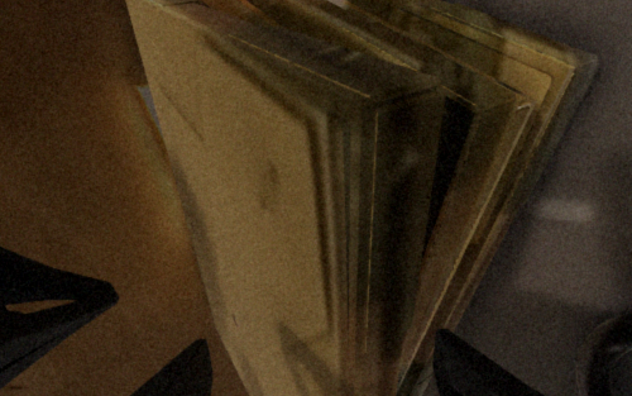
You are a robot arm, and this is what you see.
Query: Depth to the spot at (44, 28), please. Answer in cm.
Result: about 26.2 centimeters
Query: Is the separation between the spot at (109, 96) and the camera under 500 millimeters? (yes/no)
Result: yes
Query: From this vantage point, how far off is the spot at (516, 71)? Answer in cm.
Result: about 11.6 centimeters
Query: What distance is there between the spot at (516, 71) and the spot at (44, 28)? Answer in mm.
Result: about 287 millimeters
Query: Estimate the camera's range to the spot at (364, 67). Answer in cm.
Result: about 6.6 centimeters
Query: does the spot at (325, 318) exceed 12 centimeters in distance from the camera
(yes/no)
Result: no
